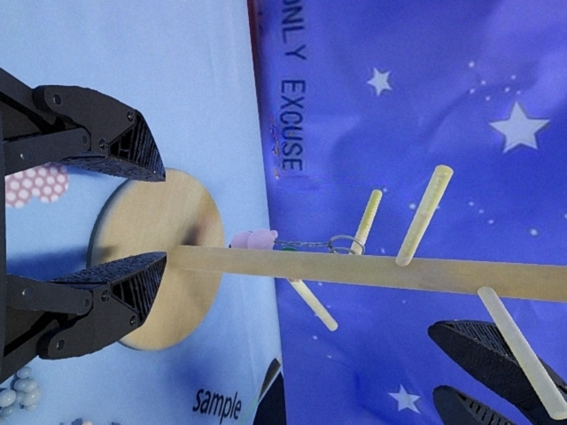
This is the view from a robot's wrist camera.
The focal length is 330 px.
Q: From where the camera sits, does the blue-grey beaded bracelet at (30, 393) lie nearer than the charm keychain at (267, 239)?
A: yes
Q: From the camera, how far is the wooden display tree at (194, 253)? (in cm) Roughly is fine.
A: Somewhere near 25 centimetres.
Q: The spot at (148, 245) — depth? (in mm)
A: 233 millimetres, roughly.
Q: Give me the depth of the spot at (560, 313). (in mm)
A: 311 millimetres, roughly.
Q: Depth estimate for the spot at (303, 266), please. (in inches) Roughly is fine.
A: About 8 inches from the camera.
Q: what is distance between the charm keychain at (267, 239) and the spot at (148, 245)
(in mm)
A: Straight line: 86 millimetres.
